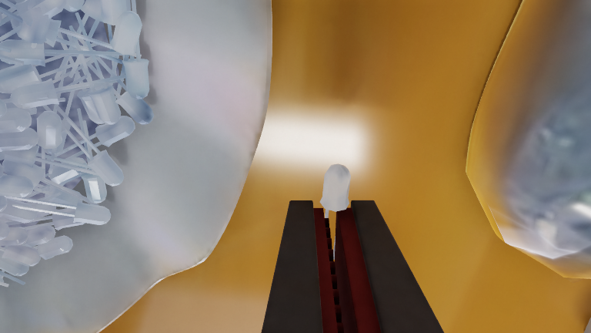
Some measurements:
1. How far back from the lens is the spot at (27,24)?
Looks like 9.4 centimetres.
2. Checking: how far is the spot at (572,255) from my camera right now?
Looks like 12.0 centimetres.
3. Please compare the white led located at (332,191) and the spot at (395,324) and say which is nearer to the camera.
Going with the spot at (395,324).
